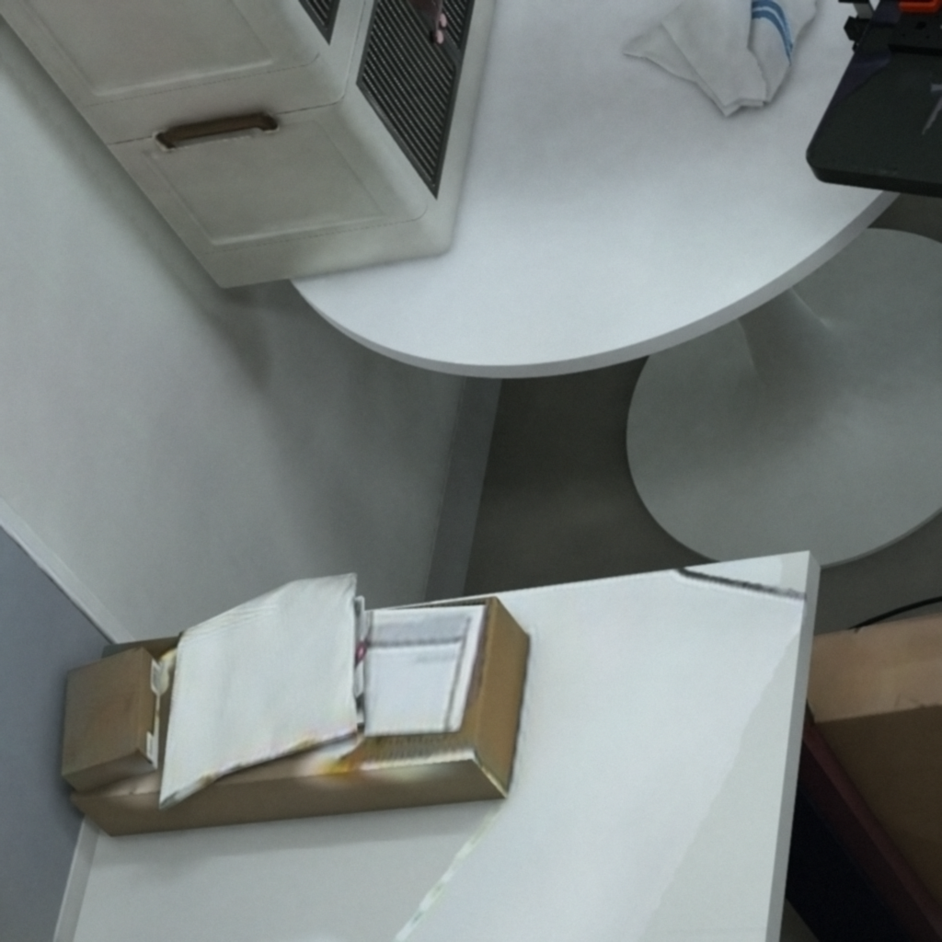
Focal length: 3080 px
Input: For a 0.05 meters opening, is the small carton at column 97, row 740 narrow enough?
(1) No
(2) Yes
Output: 1
